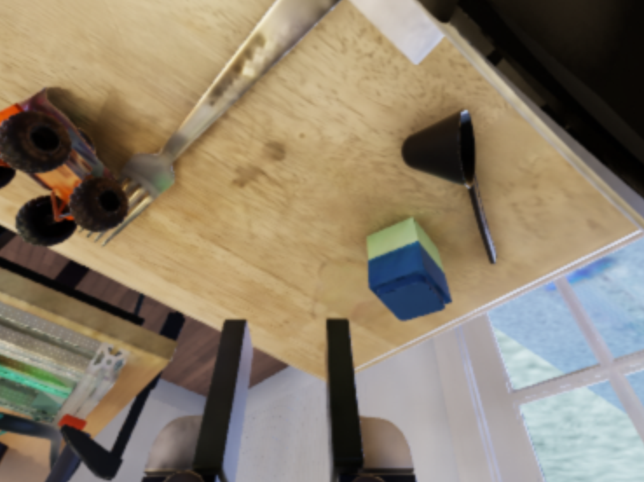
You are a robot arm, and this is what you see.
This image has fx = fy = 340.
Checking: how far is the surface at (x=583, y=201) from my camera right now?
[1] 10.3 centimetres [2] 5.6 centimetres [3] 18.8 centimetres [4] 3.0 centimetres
[3] 18.8 centimetres
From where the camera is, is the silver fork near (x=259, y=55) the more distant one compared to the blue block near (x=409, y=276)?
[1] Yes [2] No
[2] No
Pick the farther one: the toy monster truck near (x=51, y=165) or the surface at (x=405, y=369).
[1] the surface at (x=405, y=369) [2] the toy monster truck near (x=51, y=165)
[1] the surface at (x=405, y=369)
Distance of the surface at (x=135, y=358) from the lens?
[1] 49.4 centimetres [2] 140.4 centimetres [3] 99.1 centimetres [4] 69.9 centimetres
[1] 49.4 centimetres
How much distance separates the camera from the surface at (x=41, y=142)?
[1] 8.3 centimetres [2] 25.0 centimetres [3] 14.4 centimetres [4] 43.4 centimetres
[3] 14.4 centimetres
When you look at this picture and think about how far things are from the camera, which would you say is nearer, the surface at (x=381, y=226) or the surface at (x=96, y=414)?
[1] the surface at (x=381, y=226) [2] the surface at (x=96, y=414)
[1] the surface at (x=381, y=226)
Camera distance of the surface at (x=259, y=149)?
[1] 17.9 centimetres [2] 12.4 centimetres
[1] 17.9 centimetres
